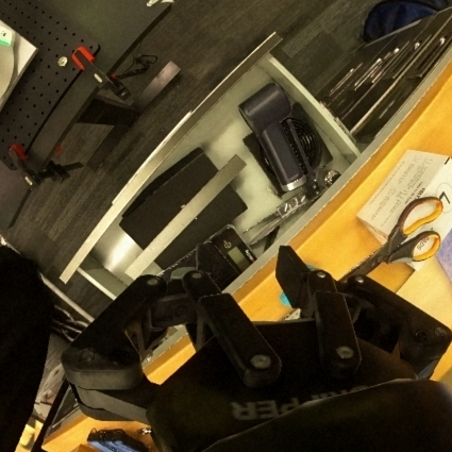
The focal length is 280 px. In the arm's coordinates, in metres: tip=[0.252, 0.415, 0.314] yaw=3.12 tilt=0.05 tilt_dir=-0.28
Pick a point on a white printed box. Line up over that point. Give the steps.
White printed box: pixel (441, 176)
Spot straight below the gripper: (219, 179)
Offset right in the picture ~ 0.262 m
Offset up in the picture ~ 0.061 m
Picture right, in the arm's axes = (cos(yaw), sin(yaw)) = (cos(3.12), sin(3.12)) = (-1.000, 0.022)
Picture up, in the arm's axes = (-sin(yaw), cos(yaw)) = (-0.022, -1.000)
Move = offset right * picture right + offset up * picture up = 0.262 * (-1.000, 0.022) + 0.061 * (-0.022, -1.000) = (-0.263, -0.055) m
Goal = tip + move = (0.252, 0.415) + (-0.263, -0.055) = (-0.011, 0.360) m
Distance to move = sqrt((-0.263)**2 + (-0.055)**2) = 0.269 m
Lined up to begin with (within 0.02 m)? 0.269 >= 0.02, so no
